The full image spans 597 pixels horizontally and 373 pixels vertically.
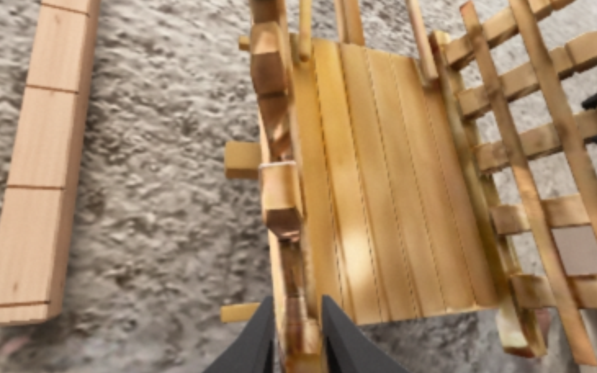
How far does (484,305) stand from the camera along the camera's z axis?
217 mm

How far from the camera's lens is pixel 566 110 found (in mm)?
217

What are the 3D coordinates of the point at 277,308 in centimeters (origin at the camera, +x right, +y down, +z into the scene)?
(-1.4, 7.7, 15.7)

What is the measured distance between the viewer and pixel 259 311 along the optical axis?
84 mm

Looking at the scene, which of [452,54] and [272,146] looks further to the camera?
[452,54]

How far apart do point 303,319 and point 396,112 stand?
0.22 meters

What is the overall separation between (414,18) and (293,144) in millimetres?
254

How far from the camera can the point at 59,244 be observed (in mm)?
173

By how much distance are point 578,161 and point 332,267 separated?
0.628ft

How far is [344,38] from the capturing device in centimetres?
29.1

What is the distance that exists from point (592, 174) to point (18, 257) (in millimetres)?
397

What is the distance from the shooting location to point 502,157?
24.1cm

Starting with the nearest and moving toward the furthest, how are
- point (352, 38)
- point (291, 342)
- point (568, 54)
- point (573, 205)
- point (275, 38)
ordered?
point (291, 342)
point (275, 38)
point (573, 205)
point (568, 54)
point (352, 38)

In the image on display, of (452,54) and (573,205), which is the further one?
(452,54)

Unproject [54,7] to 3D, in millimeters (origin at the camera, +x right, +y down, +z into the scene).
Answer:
(-207, -150, 217)

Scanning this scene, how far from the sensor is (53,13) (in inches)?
8.44

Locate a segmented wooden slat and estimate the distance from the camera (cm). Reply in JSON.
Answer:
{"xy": [36, 149], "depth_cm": 18.0}

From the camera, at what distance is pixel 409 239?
21.4cm

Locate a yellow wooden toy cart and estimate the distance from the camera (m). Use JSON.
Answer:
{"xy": [337, 133], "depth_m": 0.227}
